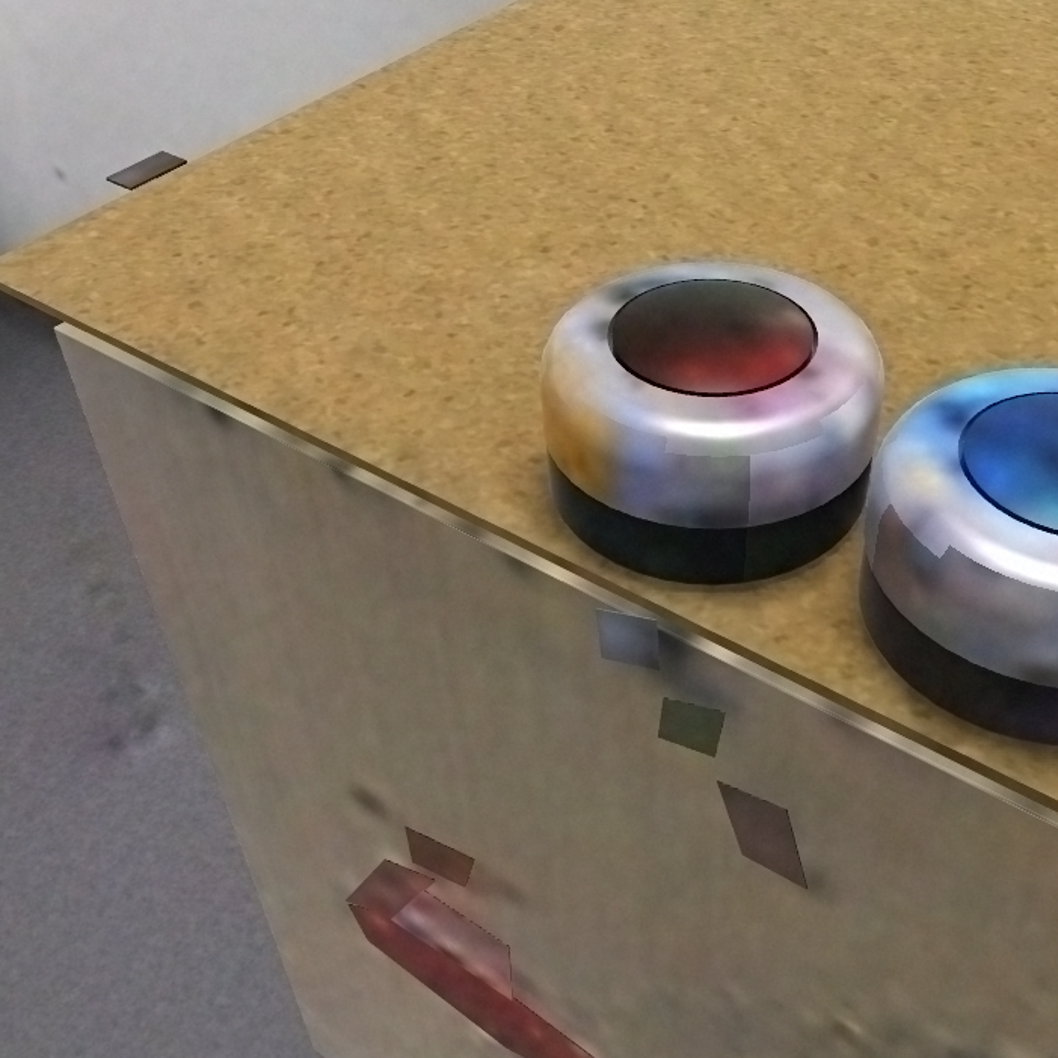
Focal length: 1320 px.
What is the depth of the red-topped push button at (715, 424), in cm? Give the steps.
Physical size ≈ 6.7 cm
Edge pixels: (543, 424), (879, 424)
Apparent size = 879 - 543 = 336 px
Depth = focal length * physical size / apparent size = 1320 * 6.7 / 336 = 26.3 cm
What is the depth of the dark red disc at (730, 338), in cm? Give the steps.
Physical size ≈ 4.1 cm
Edge pixels: (611, 338), (813, 338)
Apparent size = 813 - 611 = 202 px
Depth = focal length * physical size / apparent size = 1320 * 4.1 / 202 = 26.8 cm
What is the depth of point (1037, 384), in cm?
25.4
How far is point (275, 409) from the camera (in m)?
0.317
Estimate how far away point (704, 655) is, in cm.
26.1
